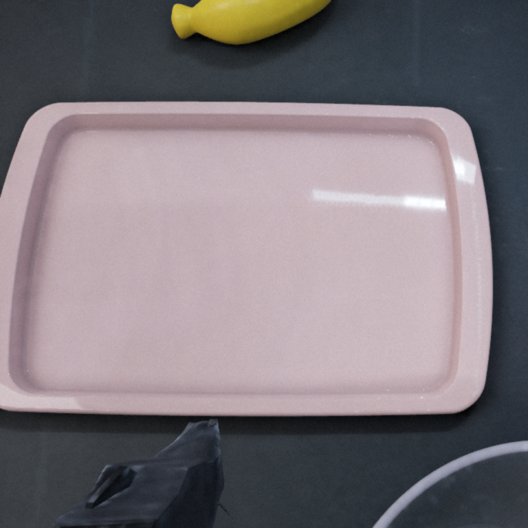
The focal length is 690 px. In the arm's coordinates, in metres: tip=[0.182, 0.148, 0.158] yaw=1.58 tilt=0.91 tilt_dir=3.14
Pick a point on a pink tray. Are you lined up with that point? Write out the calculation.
Pink tray: at (312, 260)
Spot straight below the gripper: (356, 473)
Gap right in the picture ≈ -0.020 m
Gap up in the picture ≈ 0.094 m
Picture right, in the arm's axes = (cos(yaw), sin(yaw)) = (cos(1.58), sin(1.58)) = (-0.009, 1.000)
Picture up, in the arm's axes = (-sin(yaw), cos(yaw)) = (-1.000, -0.009)
Move = gap right · picture right + gap up · picture up = -0.020 · (-0.009, 1.000) + 0.094 · (-1.000, -0.009) = (-0.094, -0.021) m
New position = tip + move = (0.182, 0.148) + (-0.094, -0.021) = (0.088, 0.127) m
Length of the move = √((-0.094)² + (-0.021)²) = 0.096 m
Lined up (within 0.02 m)? 0.096 ≥ 0.02, so no
